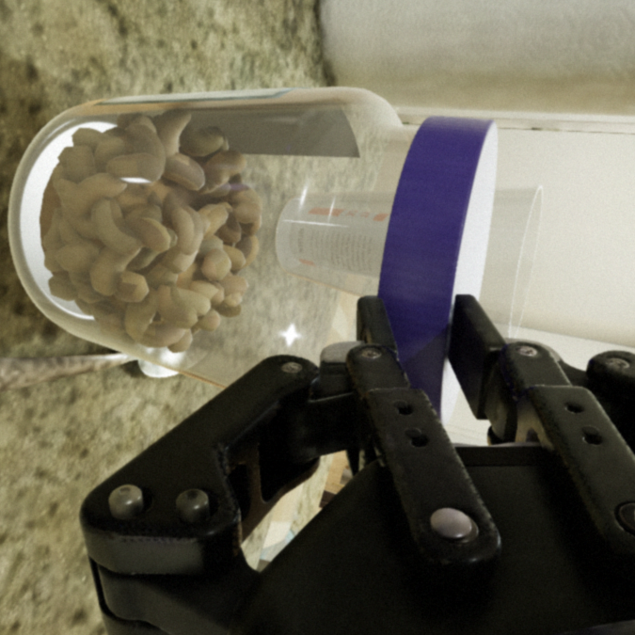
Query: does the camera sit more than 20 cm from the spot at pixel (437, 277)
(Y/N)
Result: N.
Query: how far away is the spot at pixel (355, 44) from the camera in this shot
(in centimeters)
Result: 43.0 cm.
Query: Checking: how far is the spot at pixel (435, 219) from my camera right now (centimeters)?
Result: 15.8 cm.
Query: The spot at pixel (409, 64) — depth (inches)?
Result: 16.6 in.
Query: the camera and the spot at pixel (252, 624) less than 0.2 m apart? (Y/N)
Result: Y.
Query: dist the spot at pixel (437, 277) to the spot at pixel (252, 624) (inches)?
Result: 4.3 in.
